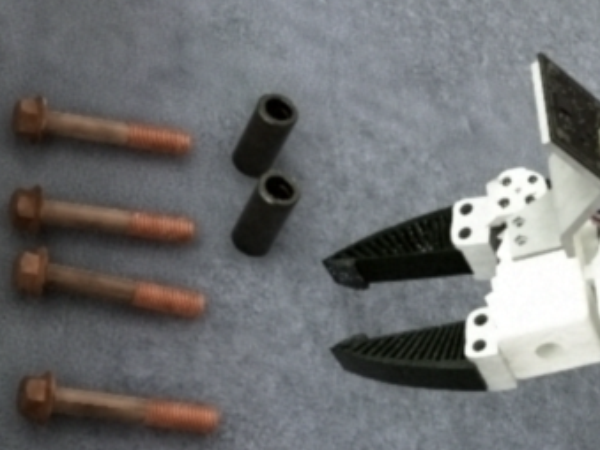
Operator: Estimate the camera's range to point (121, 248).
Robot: 649 mm
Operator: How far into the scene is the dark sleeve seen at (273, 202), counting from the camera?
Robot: 642 mm
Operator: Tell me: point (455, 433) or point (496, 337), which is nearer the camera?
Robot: Point (496, 337)
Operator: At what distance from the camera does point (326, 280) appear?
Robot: 677 mm
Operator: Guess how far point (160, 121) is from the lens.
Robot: 697 mm
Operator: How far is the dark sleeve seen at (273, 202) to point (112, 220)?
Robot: 63 mm
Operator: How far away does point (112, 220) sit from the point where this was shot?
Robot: 641 mm
